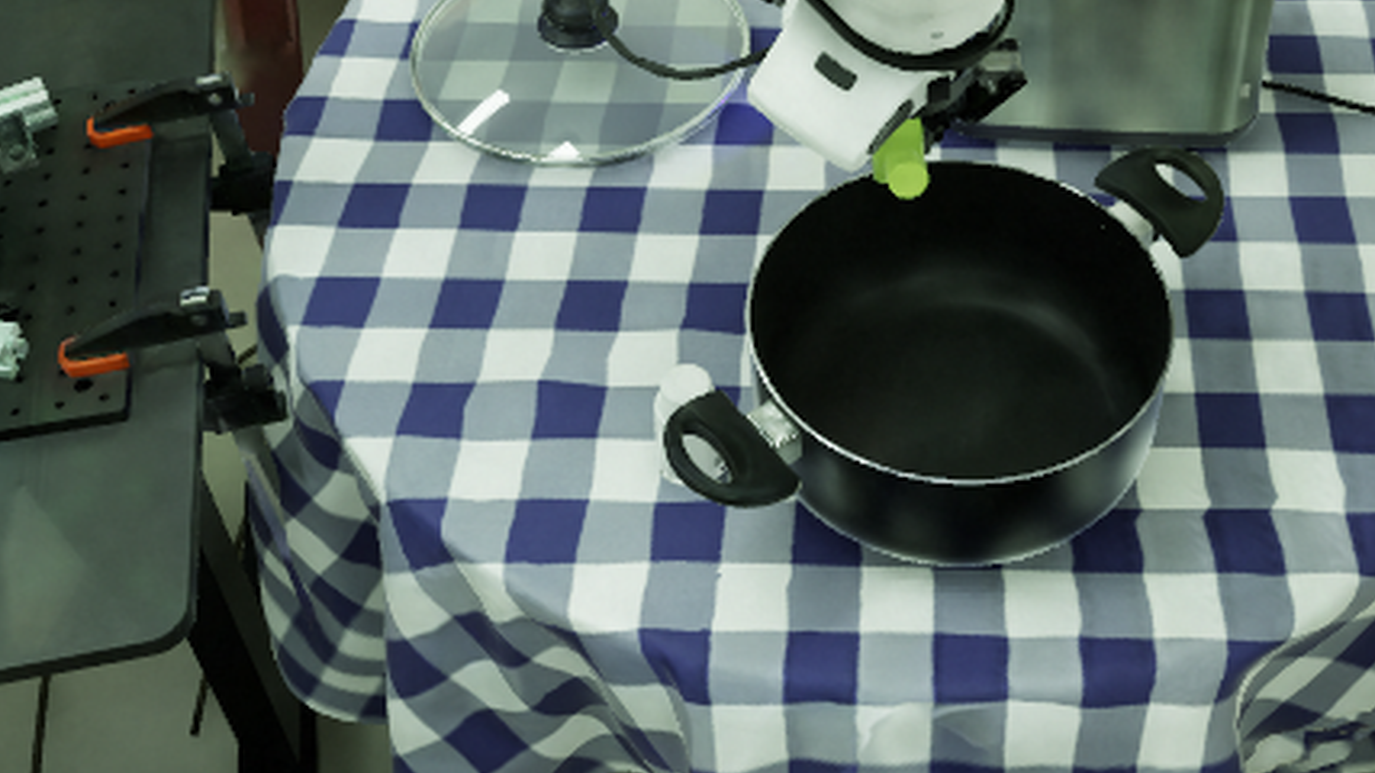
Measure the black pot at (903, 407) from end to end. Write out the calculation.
Real span ≈ 25.2 cm
Edges: (757, 266), (1161, 391)
Span in the image = √((1161 − 757)² + (391 − 266)²) = 423 px
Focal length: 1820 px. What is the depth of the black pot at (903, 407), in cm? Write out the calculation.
Depth = focal length × real span ÷ span in the image = 1820 × 25.2 ÷ 423 = 108.4 cm
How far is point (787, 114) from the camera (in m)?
0.821
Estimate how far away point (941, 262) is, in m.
1.173
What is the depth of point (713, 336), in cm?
115.4
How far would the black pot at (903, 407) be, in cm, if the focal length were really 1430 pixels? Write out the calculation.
Depth = focal length × real span ÷ span in the image = 1430 × 25.2 ÷ 423 = 85.2 cm
